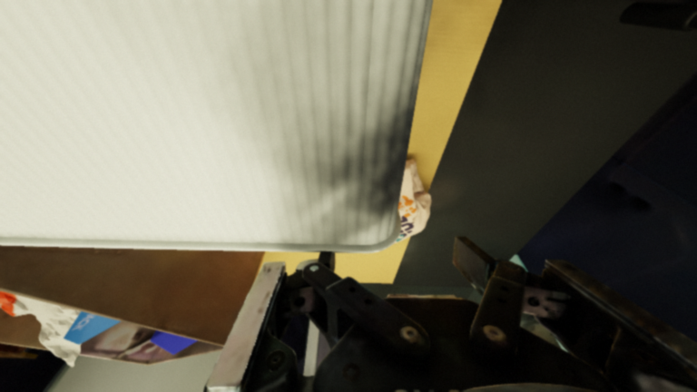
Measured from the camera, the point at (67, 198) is 11.2 centimetres away.
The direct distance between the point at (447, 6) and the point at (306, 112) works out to 31.2 centimetres.
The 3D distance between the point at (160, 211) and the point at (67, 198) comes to 4.4 centimetres.
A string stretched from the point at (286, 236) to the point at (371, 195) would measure 5.9 centimetres.
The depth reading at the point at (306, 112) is 8.3 centimetres.
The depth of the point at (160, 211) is 11.8 centimetres.
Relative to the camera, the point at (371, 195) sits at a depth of 10.9 centimetres.
